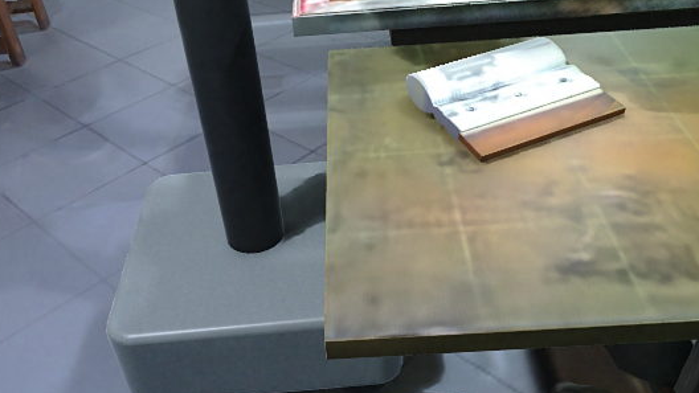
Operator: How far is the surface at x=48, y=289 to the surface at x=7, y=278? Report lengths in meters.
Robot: Estimated: 0.14 meters.
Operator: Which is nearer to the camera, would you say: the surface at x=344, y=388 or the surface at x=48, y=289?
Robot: the surface at x=344, y=388
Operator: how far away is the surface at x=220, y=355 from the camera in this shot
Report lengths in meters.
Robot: I'd estimate 1.36 meters.
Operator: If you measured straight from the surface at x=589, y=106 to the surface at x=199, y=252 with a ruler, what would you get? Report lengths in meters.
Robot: I get 1.07 meters.
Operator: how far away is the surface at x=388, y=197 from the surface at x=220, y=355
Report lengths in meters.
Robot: About 0.92 meters, straight-line.
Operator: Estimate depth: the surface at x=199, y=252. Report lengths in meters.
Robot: 1.51 meters.
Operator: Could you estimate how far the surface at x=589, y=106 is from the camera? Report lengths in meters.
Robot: I'd estimate 0.61 meters.
